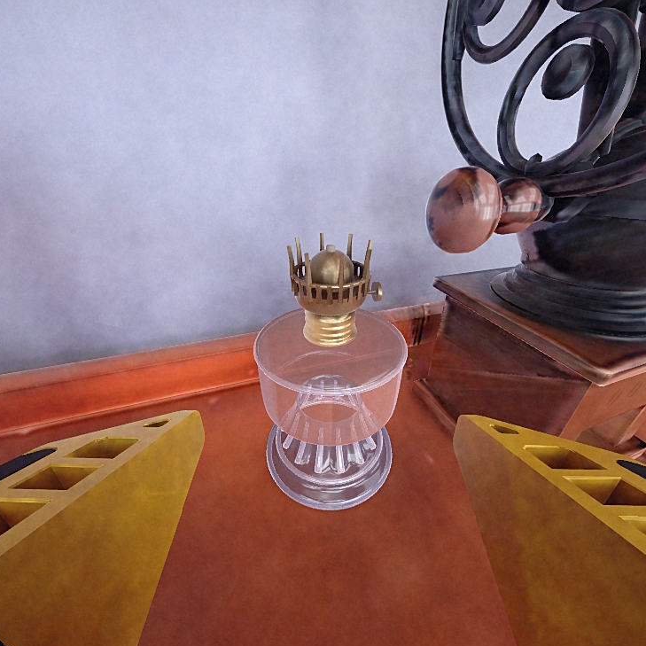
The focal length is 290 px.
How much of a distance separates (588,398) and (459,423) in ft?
0.209

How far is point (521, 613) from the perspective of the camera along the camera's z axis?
0.065m

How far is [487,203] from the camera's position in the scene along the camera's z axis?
0.079m

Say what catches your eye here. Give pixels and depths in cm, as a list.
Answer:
- clear glass oil lamp [319,414]: 10.9 cm
- brass burner [326,300]: 10.6 cm

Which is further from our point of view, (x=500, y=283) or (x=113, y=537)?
(x=500, y=283)

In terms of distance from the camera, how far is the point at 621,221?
0.319ft

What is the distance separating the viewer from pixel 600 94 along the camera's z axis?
0.089 metres

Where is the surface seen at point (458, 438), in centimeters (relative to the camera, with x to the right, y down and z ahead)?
(4.3, 3.7, 9.3)

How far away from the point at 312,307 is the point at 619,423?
17.7 cm

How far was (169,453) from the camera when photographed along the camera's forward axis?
0.079 m

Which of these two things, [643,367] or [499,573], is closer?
[499,573]

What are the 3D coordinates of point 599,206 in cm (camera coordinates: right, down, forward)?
(9.0, -3.8, 9.7)

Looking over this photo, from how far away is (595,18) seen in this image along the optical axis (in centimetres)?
7.3

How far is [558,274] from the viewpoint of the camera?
125 mm

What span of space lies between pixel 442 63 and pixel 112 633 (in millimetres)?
197

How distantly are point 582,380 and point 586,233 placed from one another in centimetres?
5.4

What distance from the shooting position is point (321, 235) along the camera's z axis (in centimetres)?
12.3

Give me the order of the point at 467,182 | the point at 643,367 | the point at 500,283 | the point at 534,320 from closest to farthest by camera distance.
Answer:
the point at 467,182 < the point at 643,367 < the point at 534,320 < the point at 500,283
